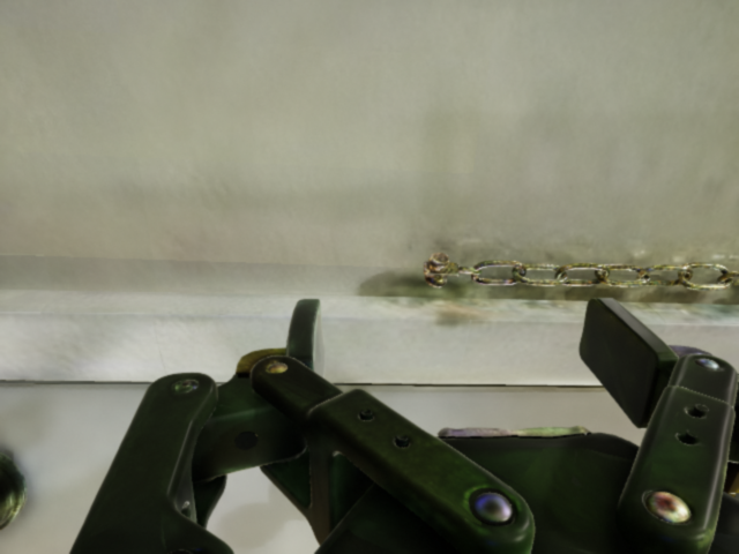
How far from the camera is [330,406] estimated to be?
93 millimetres

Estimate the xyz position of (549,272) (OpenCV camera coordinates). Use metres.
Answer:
(0.083, -0.002, 0.237)

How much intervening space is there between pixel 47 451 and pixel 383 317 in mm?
193

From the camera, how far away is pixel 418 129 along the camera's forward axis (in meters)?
0.205

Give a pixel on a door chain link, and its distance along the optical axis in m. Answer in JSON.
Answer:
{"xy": [437, 269], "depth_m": 0.215}

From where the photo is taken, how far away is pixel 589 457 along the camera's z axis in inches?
3.64

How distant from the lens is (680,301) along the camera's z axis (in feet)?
0.815

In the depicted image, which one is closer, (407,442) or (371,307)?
(407,442)

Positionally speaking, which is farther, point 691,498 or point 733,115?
point 733,115

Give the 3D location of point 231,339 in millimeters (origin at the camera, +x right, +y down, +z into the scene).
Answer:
(-60, 27, 223)

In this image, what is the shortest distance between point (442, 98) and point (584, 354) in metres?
0.109

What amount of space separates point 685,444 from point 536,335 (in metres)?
0.148

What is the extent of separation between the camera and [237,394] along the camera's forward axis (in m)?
0.112

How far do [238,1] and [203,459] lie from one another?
6.11 inches

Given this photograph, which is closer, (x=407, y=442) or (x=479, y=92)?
(x=407, y=442)

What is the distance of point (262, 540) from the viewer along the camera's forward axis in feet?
1.002

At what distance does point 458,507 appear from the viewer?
72 mm

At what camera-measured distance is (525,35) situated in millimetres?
192
